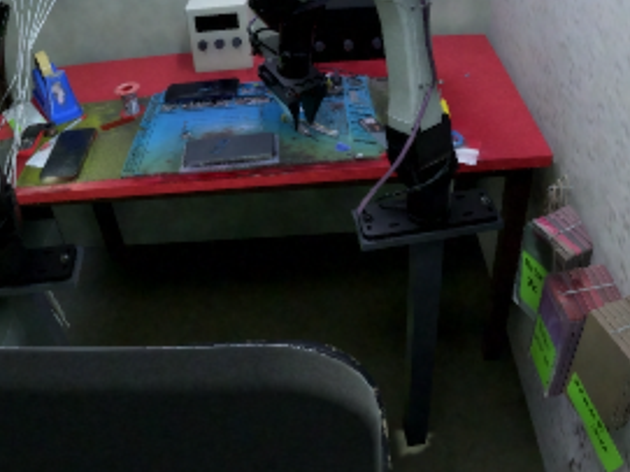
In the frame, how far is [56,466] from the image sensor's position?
19.34 inches

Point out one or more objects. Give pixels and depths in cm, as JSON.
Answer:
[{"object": "blue silicone work mat", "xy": [152, 147], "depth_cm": 115.6}]

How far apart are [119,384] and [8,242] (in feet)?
1.739

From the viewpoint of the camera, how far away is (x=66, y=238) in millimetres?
1870

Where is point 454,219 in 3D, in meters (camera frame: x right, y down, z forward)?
(0.198, -0.022, 0.909)

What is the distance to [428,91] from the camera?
2.622 ft

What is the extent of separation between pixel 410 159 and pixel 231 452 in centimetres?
49.8

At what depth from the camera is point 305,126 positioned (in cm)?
117.1

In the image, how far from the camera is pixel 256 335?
159.3cm

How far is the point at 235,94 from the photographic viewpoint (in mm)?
1255

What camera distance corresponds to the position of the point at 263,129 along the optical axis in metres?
1.176

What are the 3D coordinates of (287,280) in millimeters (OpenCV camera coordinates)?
(-74, 118, 1733)

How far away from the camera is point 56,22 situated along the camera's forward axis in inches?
55.98
